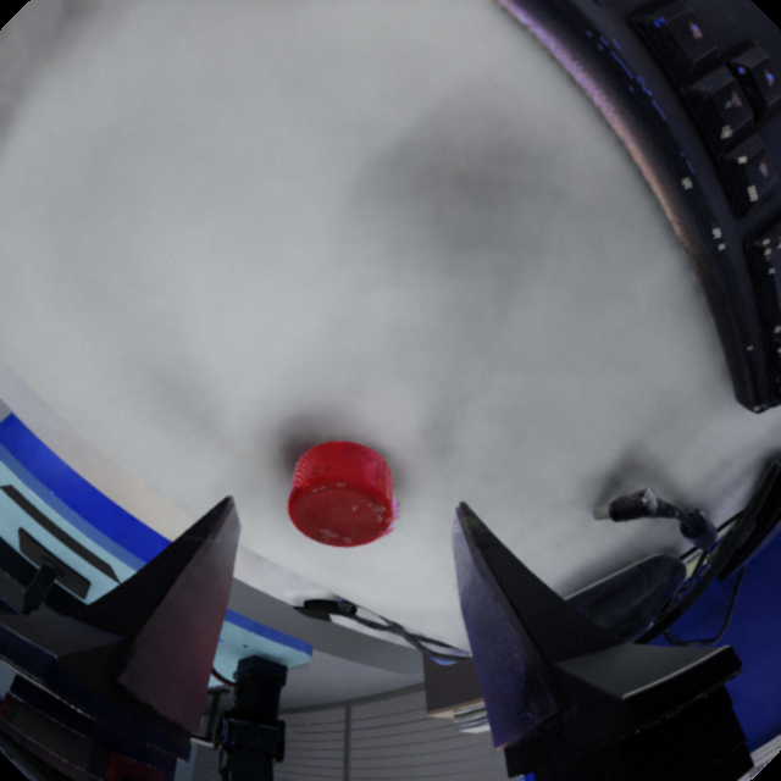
**Question:** How far off is point (x=521, y=403) from the hand's fingertips? [inches]
**Answer:** 2.4in

**Question:** Going by the picture from the wrist, should the gripper shift up or shift down to point at point (x=228, y=169)?
**Answer:** Up

**Question:** Point (x=228, y=169) on the left side of the tool?
**Answer:** Yes

**Question:** Side offset from my fingertips to point (x=415, y=502)? [inches]
**Answer:** 0.9in to the right

**Question:** Estimate how much forward motion is left before the fingertips come level with point (x=228, y=169). [inches]
**Answer:** 0.5in

